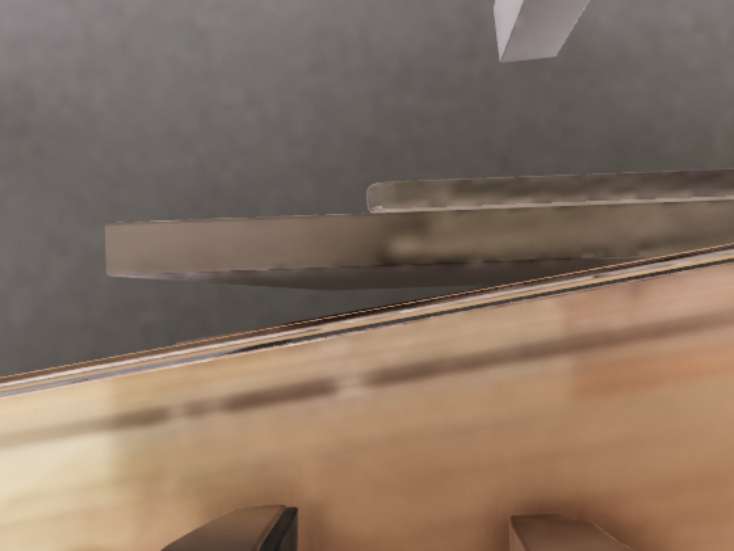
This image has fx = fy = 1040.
From where this photo was taken, how far away is point (523, 251)? Tell me briefly. Answer: Depth: 7.4 inches.
How much distance lies between point (181, 265) and point (523, 251), point to point? Tell me briefly. Answer: 2.4 inches or so.
Point (596, 535) and point (181, 265): which is further from the camera? Answer in a sentence. Answer: Point (181, 265) sits farther back.
